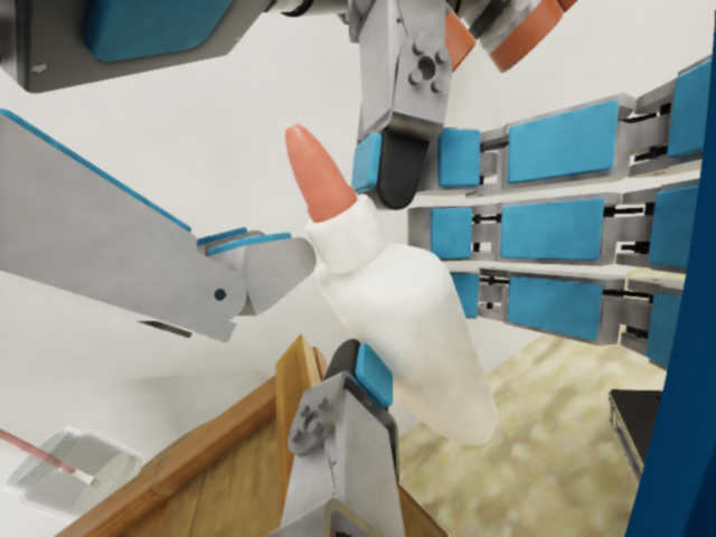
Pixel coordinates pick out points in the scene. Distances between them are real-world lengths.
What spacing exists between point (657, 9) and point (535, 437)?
1158 mm

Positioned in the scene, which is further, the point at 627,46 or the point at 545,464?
the point at 545,464

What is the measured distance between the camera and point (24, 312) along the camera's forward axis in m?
0.42

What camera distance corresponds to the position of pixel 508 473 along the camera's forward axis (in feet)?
2.37

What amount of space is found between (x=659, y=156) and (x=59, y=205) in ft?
0.52

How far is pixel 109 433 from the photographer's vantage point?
1.833ft

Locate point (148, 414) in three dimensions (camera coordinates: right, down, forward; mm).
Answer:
(-488, 340, 572)

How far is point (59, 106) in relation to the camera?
337 millimetres

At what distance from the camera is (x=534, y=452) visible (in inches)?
28.77

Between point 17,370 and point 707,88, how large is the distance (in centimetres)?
83.9

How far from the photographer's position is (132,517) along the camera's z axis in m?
0.26

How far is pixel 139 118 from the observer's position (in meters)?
0.37

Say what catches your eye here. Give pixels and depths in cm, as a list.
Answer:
- white glue bottle (402, 304): 7.5 cm
- pink paintbrush (35, 450): 26.1 cm
- clear jar (84, 482): 28.3 cm

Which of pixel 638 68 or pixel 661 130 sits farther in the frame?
pixel 638 68

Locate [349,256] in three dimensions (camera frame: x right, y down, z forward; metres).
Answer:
(-0.003, -0.004, 0.084)

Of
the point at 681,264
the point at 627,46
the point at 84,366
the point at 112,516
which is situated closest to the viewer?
the point at 681,264

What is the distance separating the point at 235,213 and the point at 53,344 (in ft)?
1.33

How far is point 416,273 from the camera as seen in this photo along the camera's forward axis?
7.8 cm
